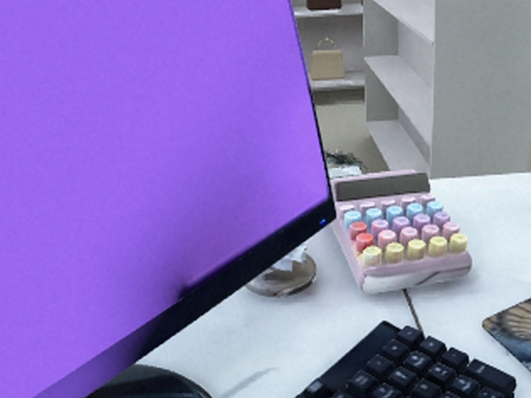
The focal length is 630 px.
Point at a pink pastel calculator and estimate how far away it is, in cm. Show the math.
Position in the image: (402, 242)
Opposite edges: (338, 238), (450, 219)
Span in pixels = √((450 - 338)² + (238 - 219)²) = 114 px
Physical span ≈ 10.8 cm
Distance from the camera = focal length · physical span / span in pixels = 630 · 10.8 / 114 = 59.7 cm
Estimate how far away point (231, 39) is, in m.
0.364
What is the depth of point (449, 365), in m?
0.418
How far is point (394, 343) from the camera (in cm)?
43.7
